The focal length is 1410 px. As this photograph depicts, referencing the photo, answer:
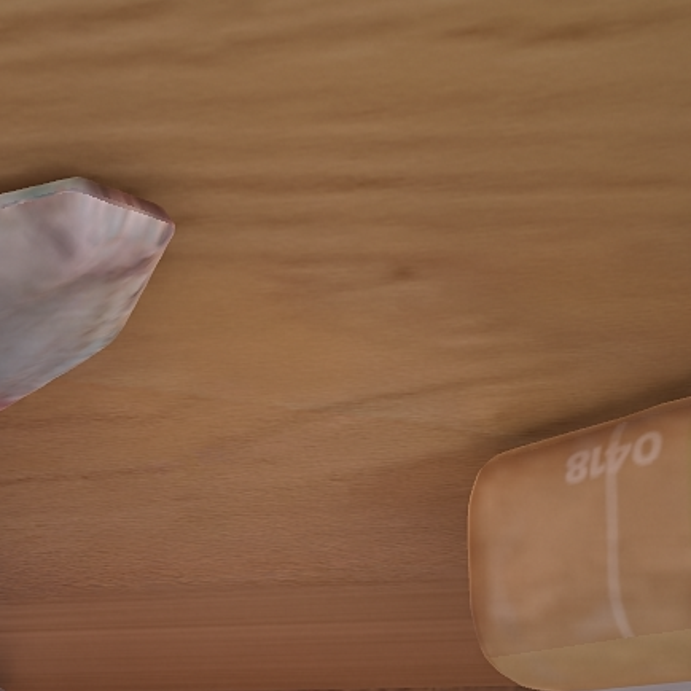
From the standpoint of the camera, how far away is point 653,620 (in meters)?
0.138

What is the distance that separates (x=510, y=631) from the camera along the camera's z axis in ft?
0.491

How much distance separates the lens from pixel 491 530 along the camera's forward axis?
0.505 feet

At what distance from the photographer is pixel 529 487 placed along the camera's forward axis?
15.2 centimetres

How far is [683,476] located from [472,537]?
0.090ft

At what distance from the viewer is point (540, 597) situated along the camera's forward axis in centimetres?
14.6

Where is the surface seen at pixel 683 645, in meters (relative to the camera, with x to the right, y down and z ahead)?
(0.033, 0.029, 0.137)

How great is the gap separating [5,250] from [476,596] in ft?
0.235

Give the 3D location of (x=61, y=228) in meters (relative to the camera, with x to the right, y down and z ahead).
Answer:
(-0.020, -0.008, 0.101)

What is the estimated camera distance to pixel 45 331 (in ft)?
0.377

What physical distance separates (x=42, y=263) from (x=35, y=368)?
0.067 ft

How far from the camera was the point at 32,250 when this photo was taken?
0.103 metres

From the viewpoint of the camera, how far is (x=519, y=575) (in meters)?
0.149

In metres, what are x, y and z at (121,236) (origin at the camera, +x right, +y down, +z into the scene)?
(-0.016, -0.008, 0.103)

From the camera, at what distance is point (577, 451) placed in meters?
0.150
